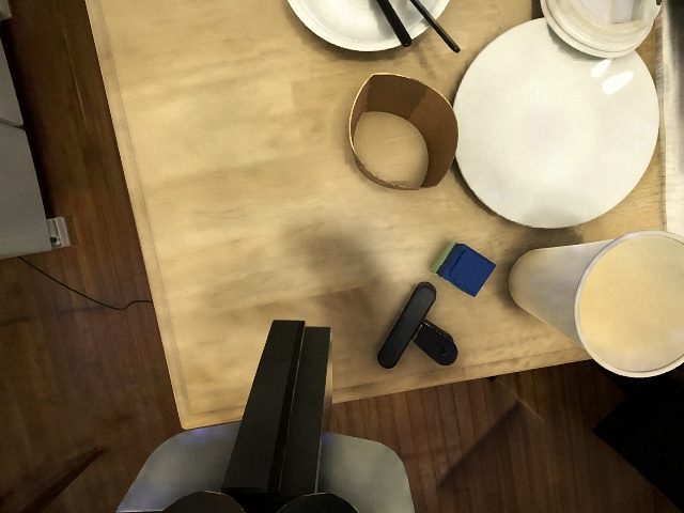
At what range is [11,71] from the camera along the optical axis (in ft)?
3.67

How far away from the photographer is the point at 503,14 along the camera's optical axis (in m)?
0.30

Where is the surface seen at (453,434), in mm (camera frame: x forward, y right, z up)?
(1265, 416, -662)

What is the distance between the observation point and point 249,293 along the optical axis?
317mm

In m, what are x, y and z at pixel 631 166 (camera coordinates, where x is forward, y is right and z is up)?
(0.290, 0.246, 0.077)

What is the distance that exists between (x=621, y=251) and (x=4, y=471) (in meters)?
1.98

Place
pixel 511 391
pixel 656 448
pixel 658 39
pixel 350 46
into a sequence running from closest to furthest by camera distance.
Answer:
pixel 350 46 → pixel 658 39 → pixel 656 448 → pixel 511 391

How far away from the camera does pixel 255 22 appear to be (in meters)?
0.30

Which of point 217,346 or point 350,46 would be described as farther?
point 217,346

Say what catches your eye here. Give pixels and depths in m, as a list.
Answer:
- white plate (548, 113): 0.297 m
- brown coffee sleeve (439, 140): 0.275 m
- white paper cup (603, 293): 0.279 m
- dark clip (412, 313): 0.303 m

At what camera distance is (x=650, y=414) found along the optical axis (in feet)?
3.27

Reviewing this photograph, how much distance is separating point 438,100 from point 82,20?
1479mm

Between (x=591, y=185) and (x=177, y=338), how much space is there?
0.40 meters

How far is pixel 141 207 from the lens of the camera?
0.31 metres

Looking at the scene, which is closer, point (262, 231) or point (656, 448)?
point (262, 231)

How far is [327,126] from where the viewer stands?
1.001 ft

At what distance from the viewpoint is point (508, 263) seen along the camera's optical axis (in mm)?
314

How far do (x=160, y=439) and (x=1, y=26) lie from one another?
1509mm
